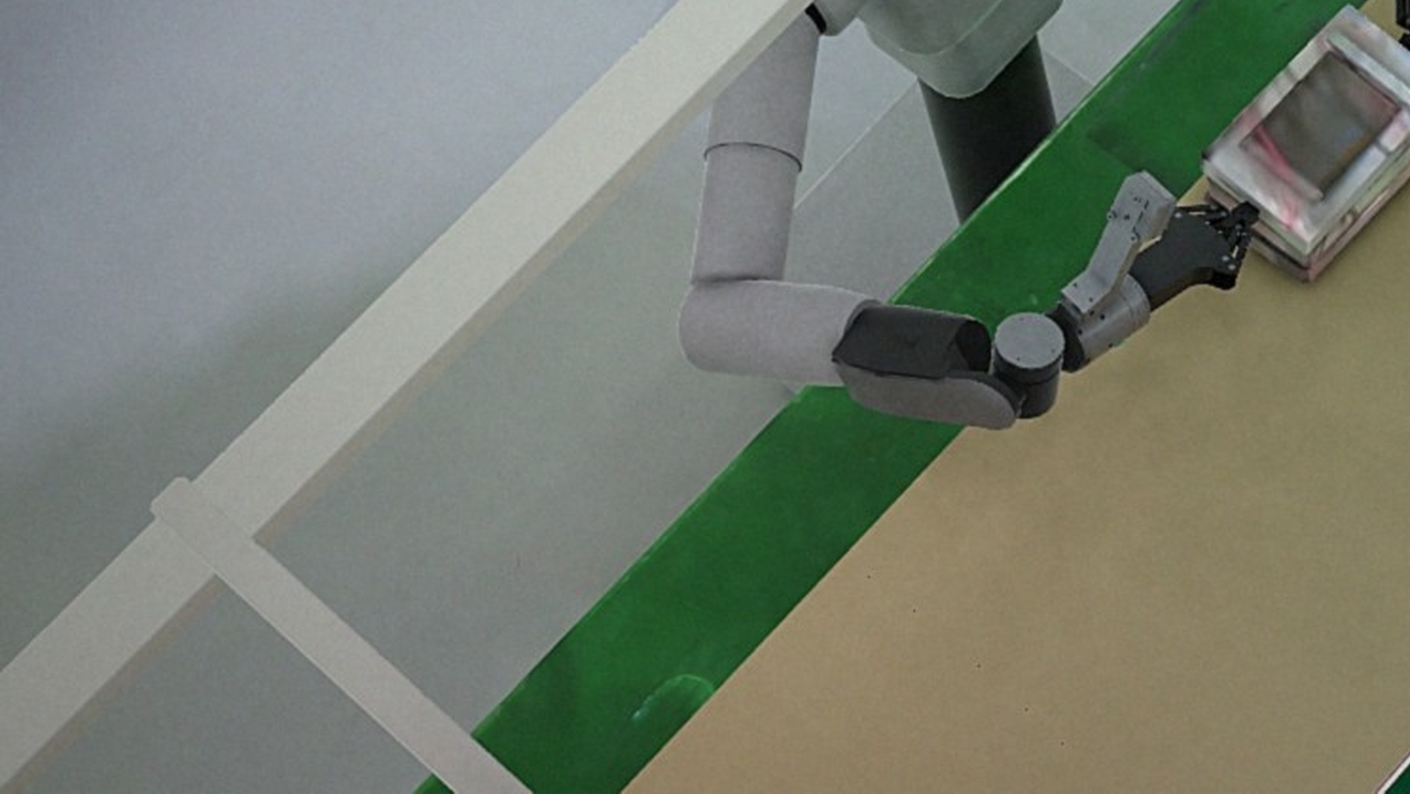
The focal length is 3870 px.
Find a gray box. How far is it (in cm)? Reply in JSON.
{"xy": [1316, 143], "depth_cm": 336.3}
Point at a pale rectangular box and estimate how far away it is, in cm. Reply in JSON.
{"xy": [1373, 207], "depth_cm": 342.3}
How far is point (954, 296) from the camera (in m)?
3.902
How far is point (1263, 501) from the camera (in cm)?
333.1
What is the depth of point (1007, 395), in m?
3.197
